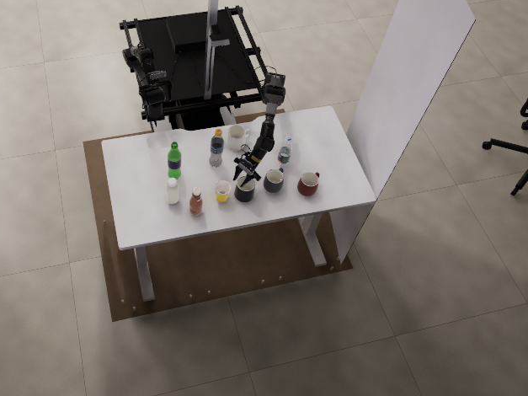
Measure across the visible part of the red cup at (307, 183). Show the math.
Physical size ≈ 11.3 cm
Edges: (306, 196), (309, 171)
Size in the image = √((309 - 306)² + (196 - 171)²) = 25 px
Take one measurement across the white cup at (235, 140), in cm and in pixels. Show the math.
Physical size ≈ 11.9 cm
Edges: (233, 149), (241, 126)
Size in the image = √((241 - 233)² + (149 - 126)²) = 24 px
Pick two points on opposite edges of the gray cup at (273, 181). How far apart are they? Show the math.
Physical size ≈ 11.3 cm
Edges: (273, 168), (273, 192)
Size in the image = 192 - 168 = 24 px
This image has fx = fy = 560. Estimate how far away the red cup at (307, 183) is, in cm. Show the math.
Depth = focal length · physical size / size in the image = 560 · 11.3 / 25 = 253.1 cm
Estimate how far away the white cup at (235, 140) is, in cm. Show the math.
Depth = focal length · physical size / size in the image = 560 · 11.9 / 24 = 277.7 cm
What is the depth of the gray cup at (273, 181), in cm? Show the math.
Depth = focal length · physical size / size in the image = 560 · 11.3 / 24 = 263.7 cm
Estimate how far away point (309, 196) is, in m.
2.601
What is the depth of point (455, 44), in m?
1.870
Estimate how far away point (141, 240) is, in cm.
243.3
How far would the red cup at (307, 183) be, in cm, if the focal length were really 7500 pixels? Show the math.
Depth = focal length · physical size / size in the image = 7500 · 11.3 / 25 = 3390.0 cm
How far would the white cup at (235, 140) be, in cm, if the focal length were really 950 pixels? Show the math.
Depth = focal length · physical size / size in the image = 950 · 11.9 / 24 = 471.0 cm
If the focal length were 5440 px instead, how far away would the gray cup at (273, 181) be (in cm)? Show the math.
Depth = focal length · physical size / size in the image = 5440 · 11.3 / 24 = 2561.3 cm
